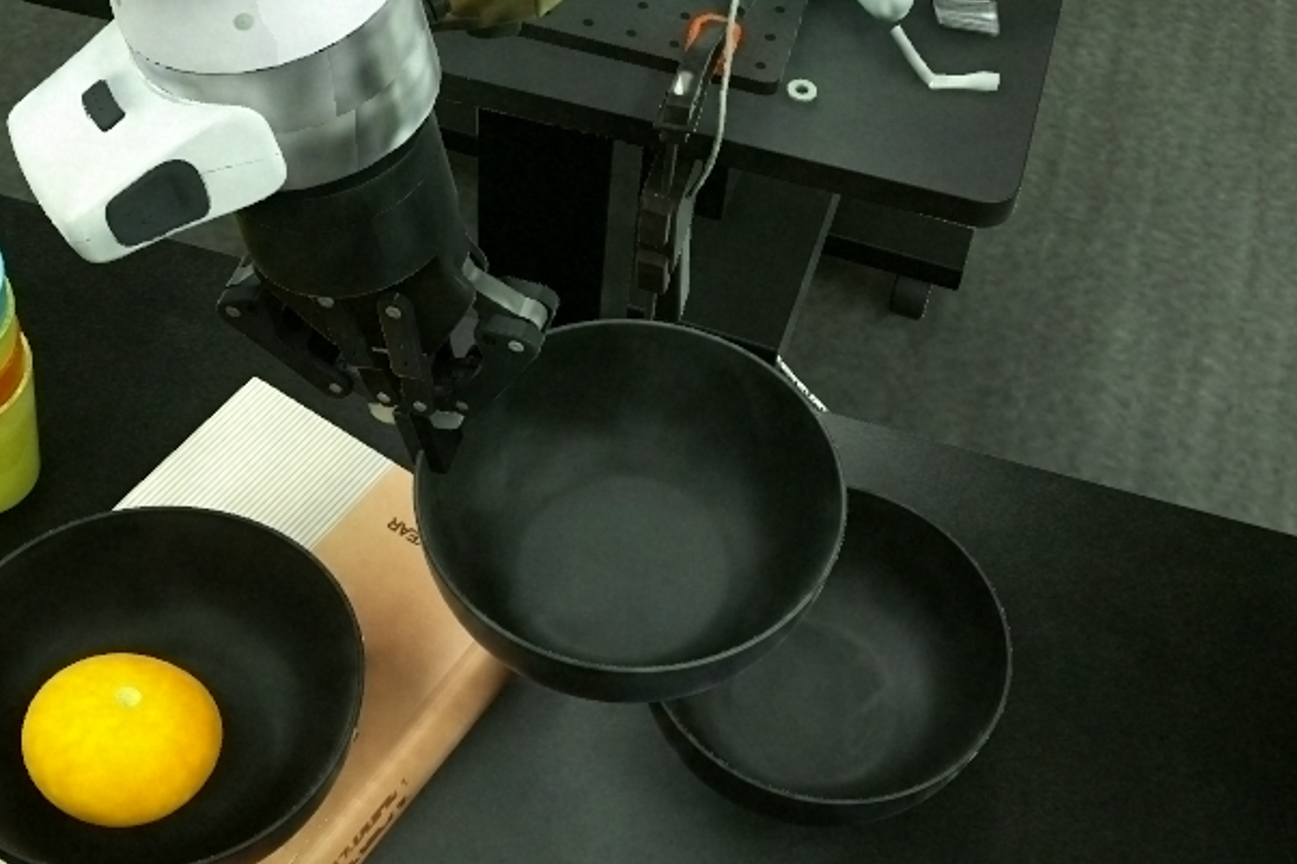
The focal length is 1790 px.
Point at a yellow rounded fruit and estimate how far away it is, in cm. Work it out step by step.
Pixel: (156, 737)
Opposite edges: (21, 740), (221, 740)
Apparent span = 221 − 21 = 200 px
Actual span ≈ 7.5 cm
Distance from the camera = focal length × actual span / apparent span = 1790 × 7.5 / 200 = 67.1 cm
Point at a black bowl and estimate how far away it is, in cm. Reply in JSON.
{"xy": [720, 481], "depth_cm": 77.1}
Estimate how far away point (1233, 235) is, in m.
2.141
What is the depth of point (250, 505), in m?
0.837
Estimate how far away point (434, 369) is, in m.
0.677
